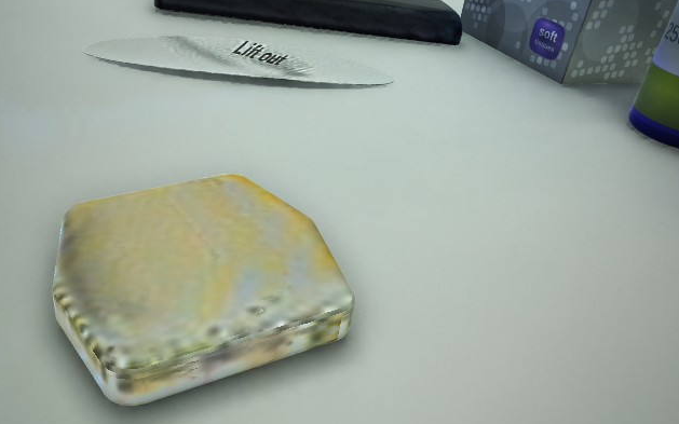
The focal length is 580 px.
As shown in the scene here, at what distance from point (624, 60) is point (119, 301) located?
352mm

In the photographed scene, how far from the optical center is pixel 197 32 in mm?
338

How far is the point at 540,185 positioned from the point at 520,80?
0.461 ft

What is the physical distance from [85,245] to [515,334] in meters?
0.113

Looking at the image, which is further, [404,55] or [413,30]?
[413,30]

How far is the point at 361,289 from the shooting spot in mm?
162

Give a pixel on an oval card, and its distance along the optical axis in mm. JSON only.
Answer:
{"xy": [297, 66], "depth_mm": 312}

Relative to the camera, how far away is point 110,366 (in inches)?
4.47

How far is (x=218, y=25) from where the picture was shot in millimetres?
358

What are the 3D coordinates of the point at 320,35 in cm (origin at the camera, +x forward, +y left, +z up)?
(37.3, 1.2, 11.3)

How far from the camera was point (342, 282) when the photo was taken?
145 millimetres

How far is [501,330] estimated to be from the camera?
15.6 cm

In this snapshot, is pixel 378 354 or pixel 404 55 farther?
pixel 404 55

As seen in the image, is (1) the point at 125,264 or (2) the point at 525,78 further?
(2) the point at 525,78

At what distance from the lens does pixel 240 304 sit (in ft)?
0.436

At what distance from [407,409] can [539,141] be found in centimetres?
18.2

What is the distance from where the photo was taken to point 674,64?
28.2 cm

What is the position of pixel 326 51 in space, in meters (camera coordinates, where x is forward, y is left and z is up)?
(0.346, 0.008, 0.095)
